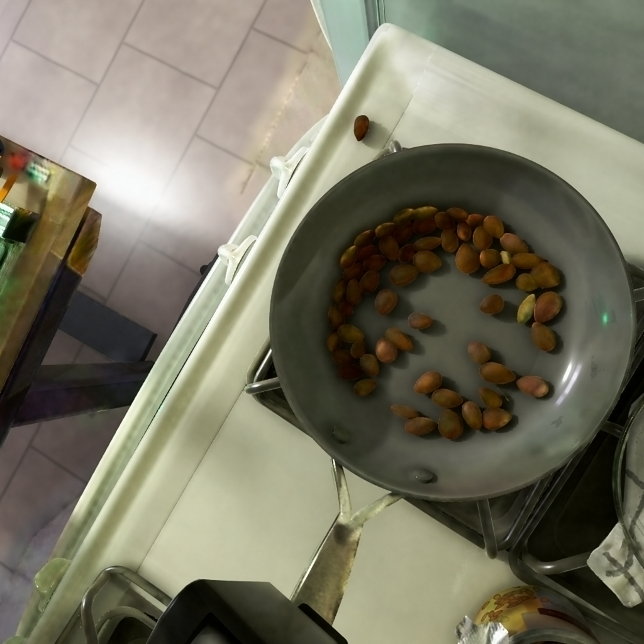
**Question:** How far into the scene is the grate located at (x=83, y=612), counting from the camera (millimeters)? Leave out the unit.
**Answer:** 388

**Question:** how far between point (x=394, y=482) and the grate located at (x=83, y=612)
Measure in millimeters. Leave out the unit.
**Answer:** 247

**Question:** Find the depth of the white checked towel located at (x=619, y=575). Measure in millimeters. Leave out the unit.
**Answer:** 322

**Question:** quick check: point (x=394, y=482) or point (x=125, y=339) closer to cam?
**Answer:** point (x=394, y=482)

